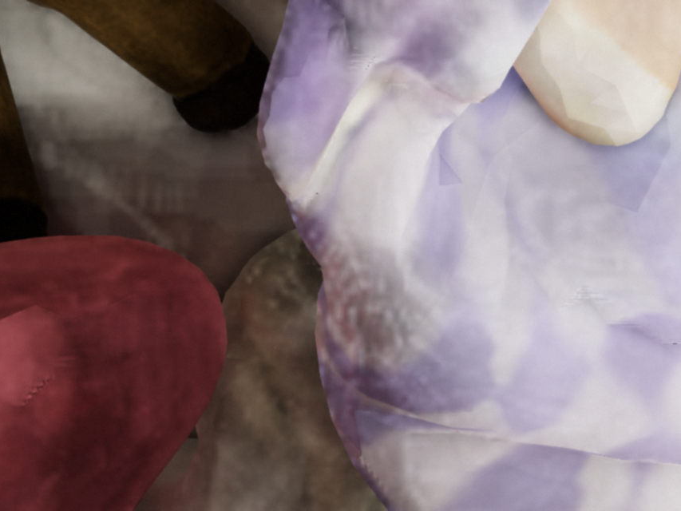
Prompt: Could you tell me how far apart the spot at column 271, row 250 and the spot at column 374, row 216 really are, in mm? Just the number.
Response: 74

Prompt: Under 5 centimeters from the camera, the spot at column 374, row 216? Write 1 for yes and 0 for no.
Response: 0

